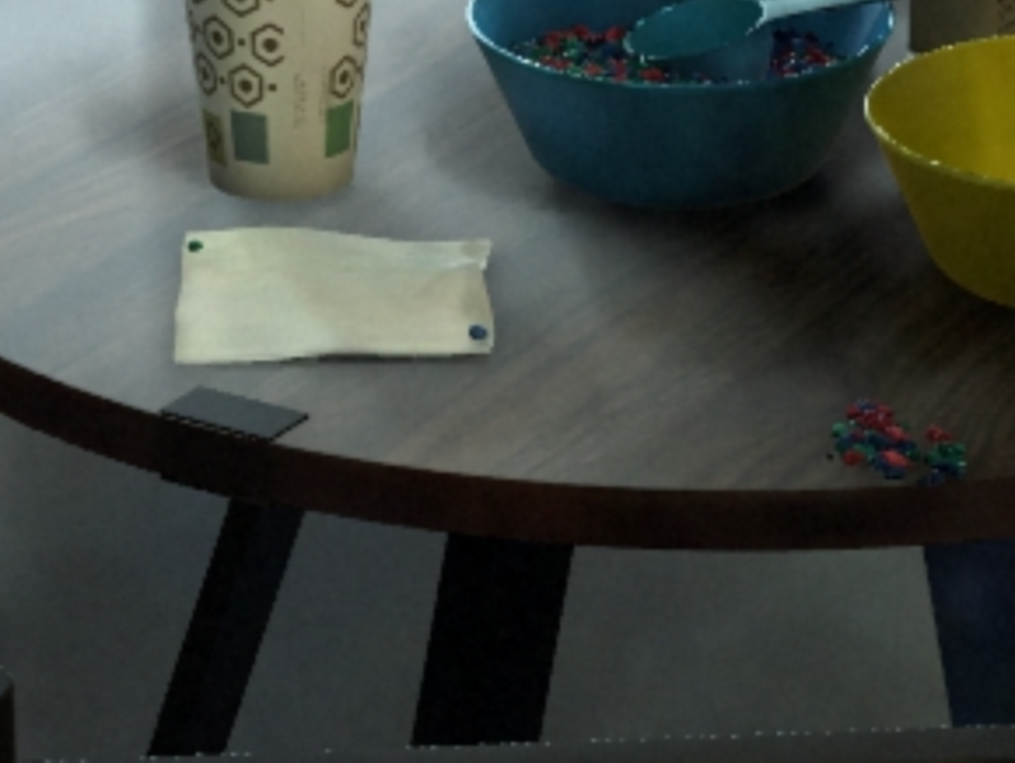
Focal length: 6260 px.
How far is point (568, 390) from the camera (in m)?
2.356
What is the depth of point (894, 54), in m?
2.707
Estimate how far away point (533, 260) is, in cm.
247.9
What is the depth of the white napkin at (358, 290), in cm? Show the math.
Actual size: about 12.1 cm
Endpoints: (179, 297), (485, 286)
Apparent size = sqrt((485 - 179)^2 + (297 - 286)^2) = 306 px
Distance from the camera = focal length * actual size / apparent size = 6260 * 12.1 / 306 = 247.5 cm
